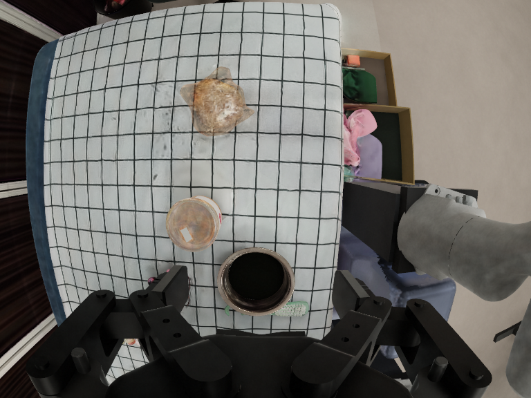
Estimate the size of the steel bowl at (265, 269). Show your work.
Real size ≈ 13.4 cm
Edges: (217, 281), (295, 281)
Size in pixels = 295 - 217 = 78 px
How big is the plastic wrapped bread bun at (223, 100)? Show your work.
Real size ≈ 9.8 cm
Edges: (191, 117), (243, 90)
Size in pixels = √((243 - 191)² + (117 - 90)²) = 59 px
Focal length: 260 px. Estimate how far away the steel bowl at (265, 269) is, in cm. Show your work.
Depth = focal length · real size / size in pixels = 260 · 13.4 / 78 = 44.7 cm
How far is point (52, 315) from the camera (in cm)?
67.7
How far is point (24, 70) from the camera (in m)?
0.51
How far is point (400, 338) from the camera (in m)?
0.09
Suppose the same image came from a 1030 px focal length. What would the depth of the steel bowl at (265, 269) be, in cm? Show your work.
Depth = focal length · real size / size in pixels = 1030 · 13.4 / 78 = 176.9 cm
